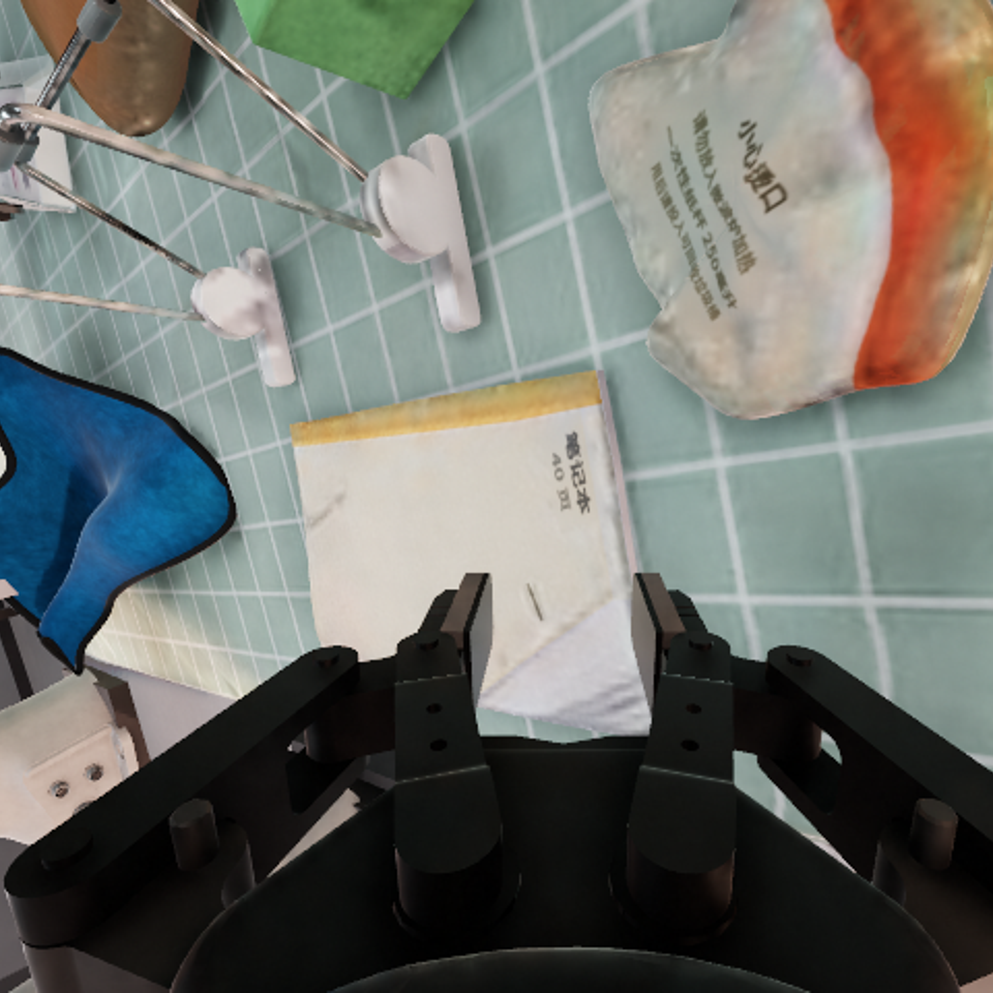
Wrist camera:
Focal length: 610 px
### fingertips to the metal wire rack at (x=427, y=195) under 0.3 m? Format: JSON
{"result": true}

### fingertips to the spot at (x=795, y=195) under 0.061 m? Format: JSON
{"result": false}

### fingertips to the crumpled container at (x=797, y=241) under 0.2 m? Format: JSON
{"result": true}

